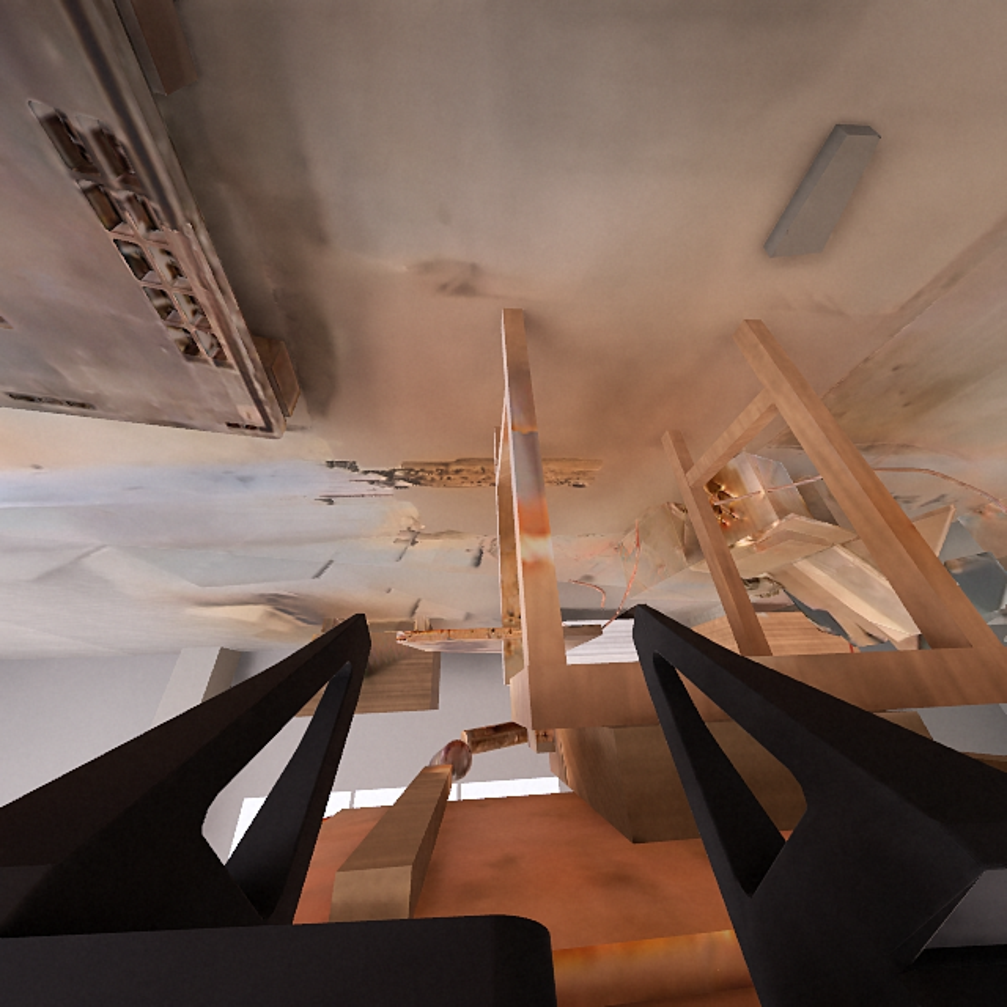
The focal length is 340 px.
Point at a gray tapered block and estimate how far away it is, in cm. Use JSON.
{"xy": [812, 216], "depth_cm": 54.2}
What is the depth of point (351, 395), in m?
0.85
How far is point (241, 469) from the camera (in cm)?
109.2
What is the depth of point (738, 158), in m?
0.51
